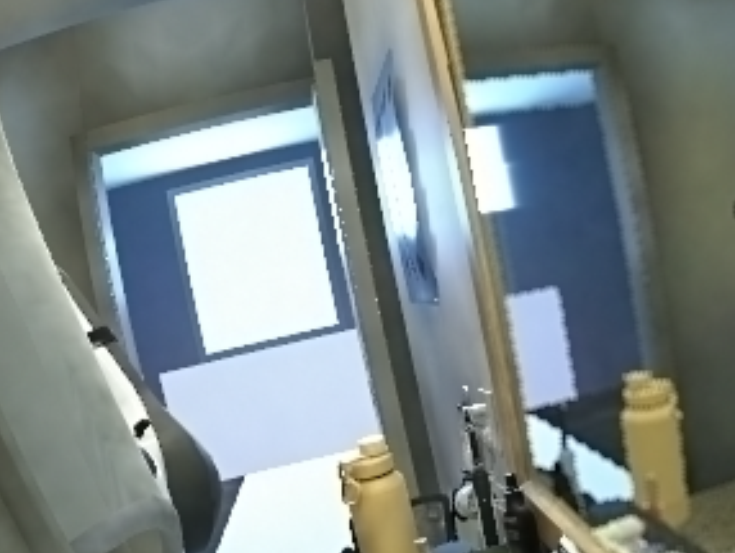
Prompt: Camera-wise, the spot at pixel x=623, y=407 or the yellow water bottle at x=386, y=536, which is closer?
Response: spot at pixel x=623, y=407

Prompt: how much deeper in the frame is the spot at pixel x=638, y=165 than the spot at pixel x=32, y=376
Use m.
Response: 0.335

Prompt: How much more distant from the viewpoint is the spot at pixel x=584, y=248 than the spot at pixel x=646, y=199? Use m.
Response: 0.133

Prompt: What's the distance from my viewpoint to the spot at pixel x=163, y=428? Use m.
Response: 0.415

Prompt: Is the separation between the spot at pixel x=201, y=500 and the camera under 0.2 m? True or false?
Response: false

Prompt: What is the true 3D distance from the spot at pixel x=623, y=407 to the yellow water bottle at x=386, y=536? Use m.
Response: 0.478

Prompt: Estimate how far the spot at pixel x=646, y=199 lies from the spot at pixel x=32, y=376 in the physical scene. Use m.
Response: 0.434

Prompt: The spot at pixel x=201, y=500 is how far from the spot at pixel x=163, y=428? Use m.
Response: 0.054

